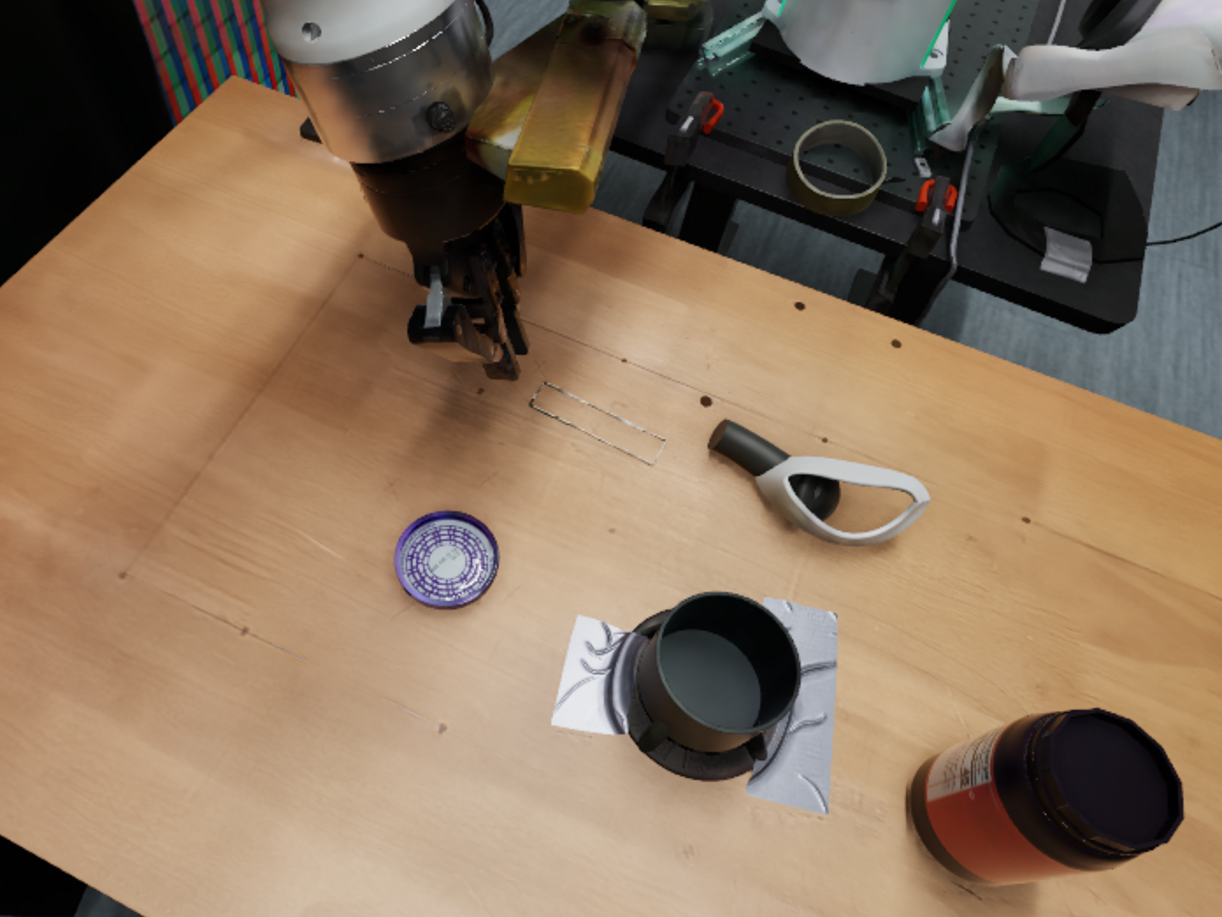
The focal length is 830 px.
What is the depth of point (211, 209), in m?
0.684
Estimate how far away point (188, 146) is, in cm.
72.1
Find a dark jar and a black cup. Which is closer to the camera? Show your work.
Dark jar: pixel (1057, 784), depth ≈ 36.4 cm
Black cup: pixel (778, 661), depth ≈ 47.4 cm
Compare the depths: 36.4 < 47.4
Closer to the camera: dark jar
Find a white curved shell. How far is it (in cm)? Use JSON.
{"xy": [1186, 20], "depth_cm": 59.5}
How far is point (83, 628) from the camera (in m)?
0.498
